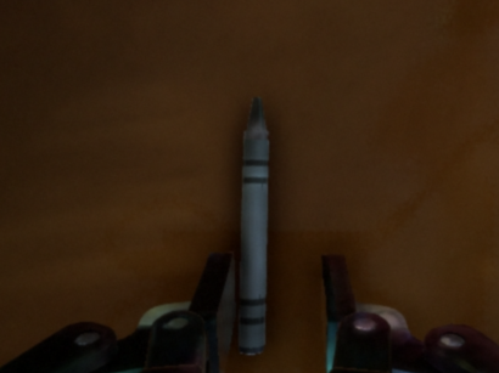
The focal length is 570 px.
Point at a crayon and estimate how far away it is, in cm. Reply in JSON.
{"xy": [252, 164], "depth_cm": 18.4}
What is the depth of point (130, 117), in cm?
19.3
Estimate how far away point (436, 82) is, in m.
0.198
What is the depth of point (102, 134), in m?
0.192
